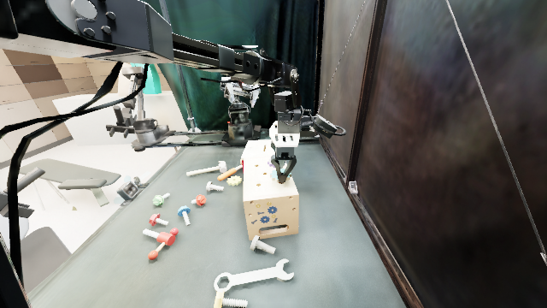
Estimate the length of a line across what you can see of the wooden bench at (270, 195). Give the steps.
Actual span ~ 23.7 cm
Endpoints: (266, 155), (275, 236)
Span in pixels = sqrt((275 - 266)**2 + (236 - 155)**2) = 81 px
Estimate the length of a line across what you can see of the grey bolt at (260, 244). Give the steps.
Actual span ~ 5.6 cm
Endpoints: (252, 242), (275, 249)
Span in pixels = sqrt((275 - 252)**2 + (249 - 242)**2) = 24 px
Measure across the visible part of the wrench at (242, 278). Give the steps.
Actual span ~ 14.2 cm
Endpoints: (214, 284), (283, 271)
Span in pixels = sqrt((283 - 214)**2 + (284 - 271)**2) = 70 px
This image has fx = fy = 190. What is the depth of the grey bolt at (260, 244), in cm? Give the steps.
Depth = focal length * actual span / span in pixels = 190 * 5.6 / 24 = 44.3 cm
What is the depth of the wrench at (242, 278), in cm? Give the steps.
Depth = focal length * actual span / span in pixels = 190 * 14.2 / 70 = 38.5 cm
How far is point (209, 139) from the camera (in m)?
1.111
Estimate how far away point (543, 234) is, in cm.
17.8
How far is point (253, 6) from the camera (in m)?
0.902
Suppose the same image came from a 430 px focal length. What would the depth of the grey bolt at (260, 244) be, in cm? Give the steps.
Depth = focal length * actual span / span in pixels = 430 * 5.6 / 24 = 100.3 cm
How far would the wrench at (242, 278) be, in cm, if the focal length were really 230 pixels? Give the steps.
Depth = focal length * actual span / span in pixels = 230 * 14.2 / 70 = 46.7 cm
